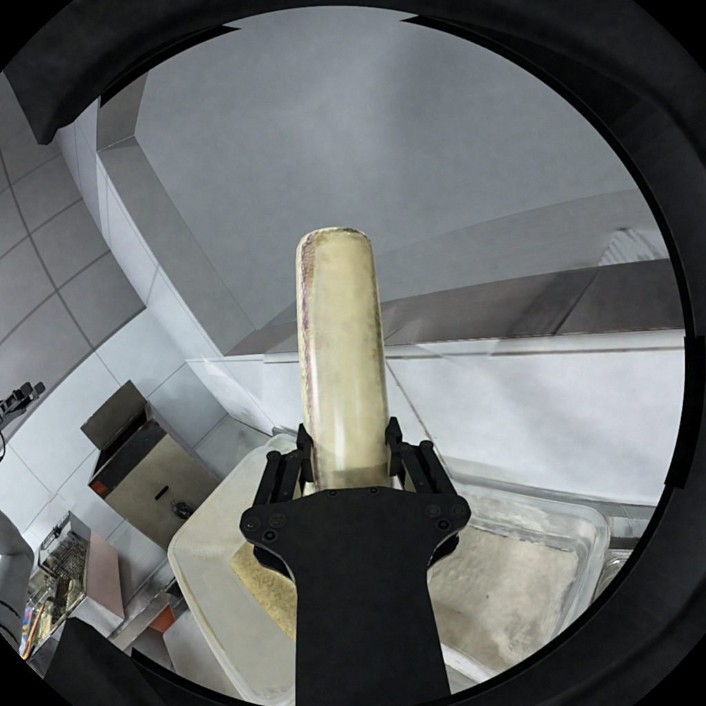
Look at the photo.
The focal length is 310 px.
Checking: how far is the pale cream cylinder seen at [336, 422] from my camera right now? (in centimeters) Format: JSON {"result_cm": 15.1}
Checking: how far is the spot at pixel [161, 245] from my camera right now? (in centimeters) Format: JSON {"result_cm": 64.3}
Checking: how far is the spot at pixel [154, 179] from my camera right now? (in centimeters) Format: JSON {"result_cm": 61.2}
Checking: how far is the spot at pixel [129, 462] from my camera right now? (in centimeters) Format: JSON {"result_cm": 65.2}
